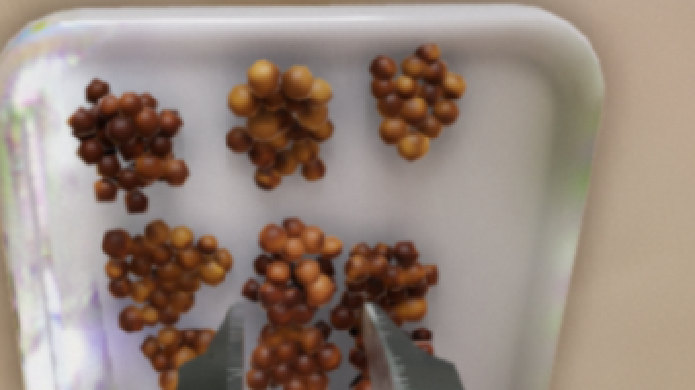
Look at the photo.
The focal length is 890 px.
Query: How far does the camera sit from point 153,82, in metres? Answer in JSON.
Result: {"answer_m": 0.201}
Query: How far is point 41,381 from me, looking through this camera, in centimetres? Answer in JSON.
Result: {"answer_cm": 22.7}
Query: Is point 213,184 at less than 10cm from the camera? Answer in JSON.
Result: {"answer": false}
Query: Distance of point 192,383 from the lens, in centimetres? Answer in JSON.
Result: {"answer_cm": 15.9}
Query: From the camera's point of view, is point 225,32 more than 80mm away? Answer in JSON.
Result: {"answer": true}
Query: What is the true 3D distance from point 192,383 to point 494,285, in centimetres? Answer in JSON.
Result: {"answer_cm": 10.7}
